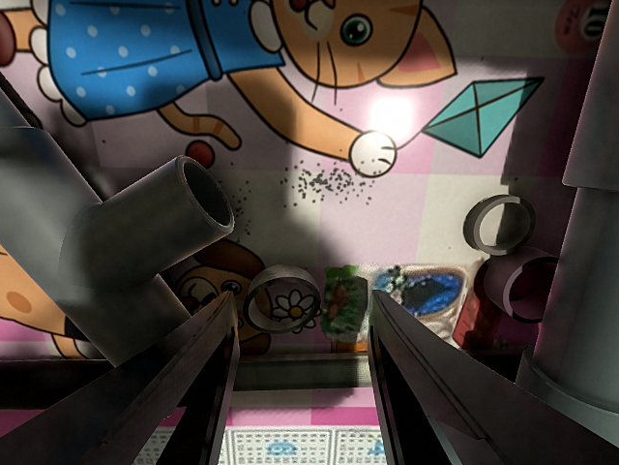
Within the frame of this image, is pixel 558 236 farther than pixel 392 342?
Yes

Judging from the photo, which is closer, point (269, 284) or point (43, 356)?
point (269, 284)

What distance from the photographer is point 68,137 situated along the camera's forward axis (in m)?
0.090

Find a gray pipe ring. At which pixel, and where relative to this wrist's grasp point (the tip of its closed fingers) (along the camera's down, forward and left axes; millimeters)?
[262,321], offset (8, 9, 15)

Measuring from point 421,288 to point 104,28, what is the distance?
13.6cm

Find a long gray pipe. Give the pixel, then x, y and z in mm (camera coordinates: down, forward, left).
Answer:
(103, 251), at (5, 73, 55)

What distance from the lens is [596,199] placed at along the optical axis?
76mm

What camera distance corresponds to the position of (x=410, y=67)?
3.37 inches

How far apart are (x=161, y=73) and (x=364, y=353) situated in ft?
0.413

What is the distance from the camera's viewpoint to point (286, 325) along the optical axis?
11.2 centimetres

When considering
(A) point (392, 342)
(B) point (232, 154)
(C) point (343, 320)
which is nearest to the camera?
(A) point (392, 342)

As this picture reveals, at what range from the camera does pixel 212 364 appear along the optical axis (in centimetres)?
8.6

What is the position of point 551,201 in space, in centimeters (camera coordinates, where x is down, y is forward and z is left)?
(-1.1, 10.0, -8.7)

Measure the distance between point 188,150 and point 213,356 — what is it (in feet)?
0.221

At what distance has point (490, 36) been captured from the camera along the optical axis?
83 millimetres

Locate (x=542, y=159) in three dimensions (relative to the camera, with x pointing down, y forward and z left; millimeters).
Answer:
(-25, 95, -79)

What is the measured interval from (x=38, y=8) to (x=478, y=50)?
0.129m

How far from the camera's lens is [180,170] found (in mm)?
72

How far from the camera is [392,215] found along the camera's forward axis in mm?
101
